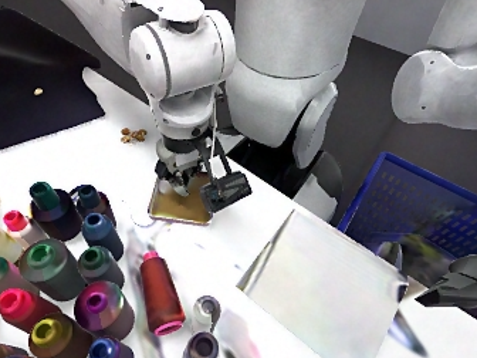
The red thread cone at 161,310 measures 4.6cm across.
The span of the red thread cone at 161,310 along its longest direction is 11.4cm.
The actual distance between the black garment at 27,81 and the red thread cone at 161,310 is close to 63.7cm.
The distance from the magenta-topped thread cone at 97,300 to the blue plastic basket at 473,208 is 126.6cm.
